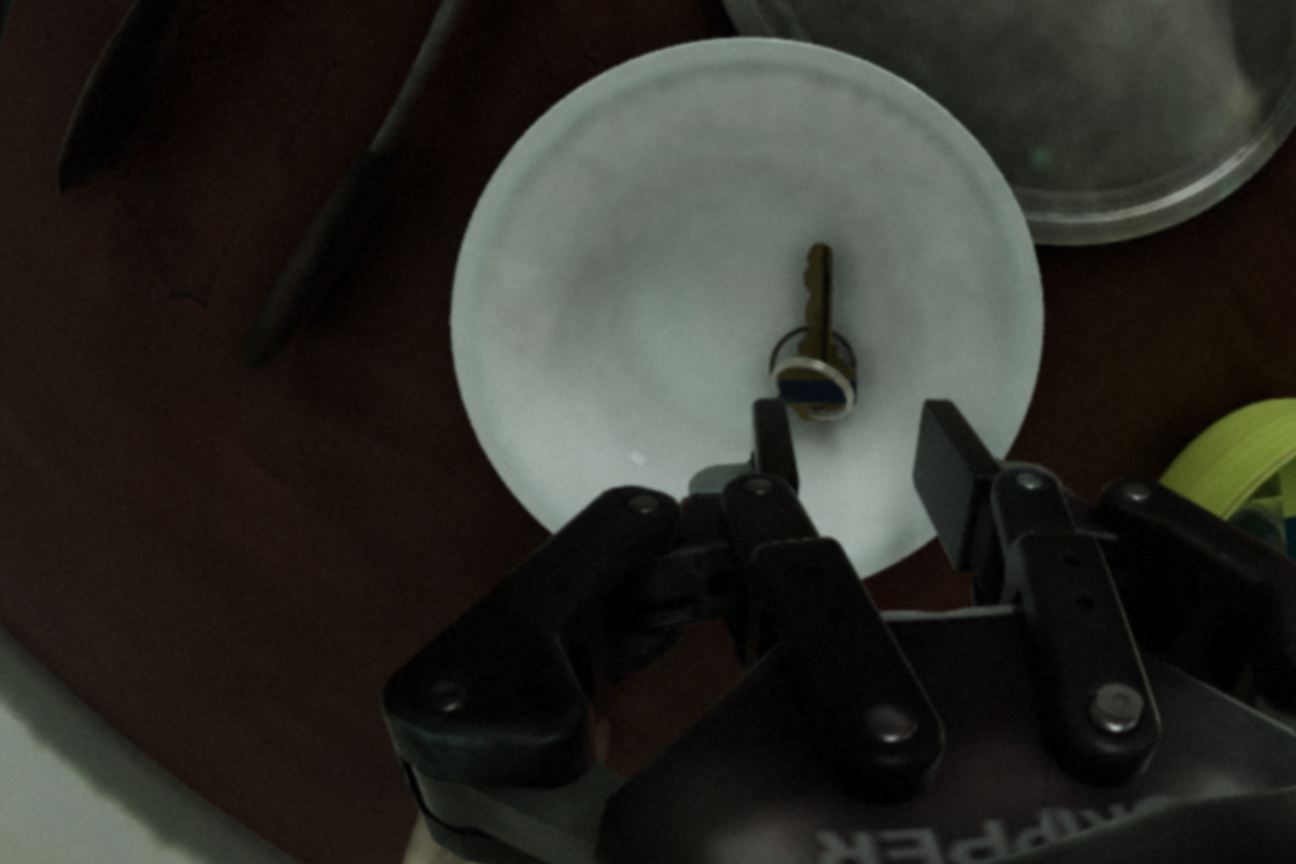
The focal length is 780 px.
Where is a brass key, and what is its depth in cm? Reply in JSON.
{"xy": [818, 356], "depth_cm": 20.1}
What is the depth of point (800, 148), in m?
0.182
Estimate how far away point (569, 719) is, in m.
0.076
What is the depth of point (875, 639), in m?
0.082
